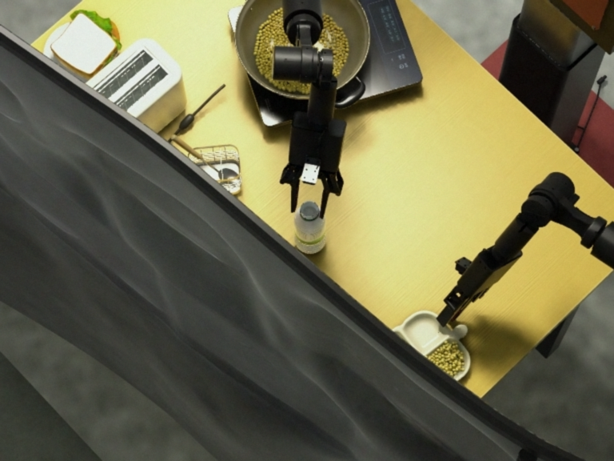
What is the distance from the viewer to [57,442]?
4190mm

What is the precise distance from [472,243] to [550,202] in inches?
14.94

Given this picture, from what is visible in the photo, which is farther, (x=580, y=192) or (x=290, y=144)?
(x=580, y=192)

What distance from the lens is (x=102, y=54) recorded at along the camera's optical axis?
363.3 centimetres

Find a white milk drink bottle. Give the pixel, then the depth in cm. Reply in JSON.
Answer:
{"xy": [311, 224], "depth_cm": 340.4}

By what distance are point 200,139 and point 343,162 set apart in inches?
11.52

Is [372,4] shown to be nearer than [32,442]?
Yes

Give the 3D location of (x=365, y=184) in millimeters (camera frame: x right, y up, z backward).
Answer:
(117, 92, -3595)

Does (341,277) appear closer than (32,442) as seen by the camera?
Yes

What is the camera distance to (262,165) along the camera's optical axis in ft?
11.842

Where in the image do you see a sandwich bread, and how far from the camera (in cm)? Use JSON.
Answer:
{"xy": [96, 48], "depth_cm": 363.7}

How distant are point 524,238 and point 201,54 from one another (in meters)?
0.844

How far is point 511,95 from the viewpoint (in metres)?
3.651

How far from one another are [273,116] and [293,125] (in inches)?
15.01

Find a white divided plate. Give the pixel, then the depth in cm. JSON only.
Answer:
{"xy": [419, 337], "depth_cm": 349.3}

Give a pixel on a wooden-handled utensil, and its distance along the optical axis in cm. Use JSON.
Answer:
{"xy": [187, 148], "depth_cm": 349.5}

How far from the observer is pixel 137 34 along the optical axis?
370.1cm

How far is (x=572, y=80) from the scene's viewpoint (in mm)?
3722

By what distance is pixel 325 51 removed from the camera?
10.161 feet

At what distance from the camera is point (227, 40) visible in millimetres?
3694

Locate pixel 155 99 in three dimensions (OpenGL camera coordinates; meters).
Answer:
(-0.294, 0.253, -3.485)

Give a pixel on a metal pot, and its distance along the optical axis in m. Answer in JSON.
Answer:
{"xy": [356, 28], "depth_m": 3.612}
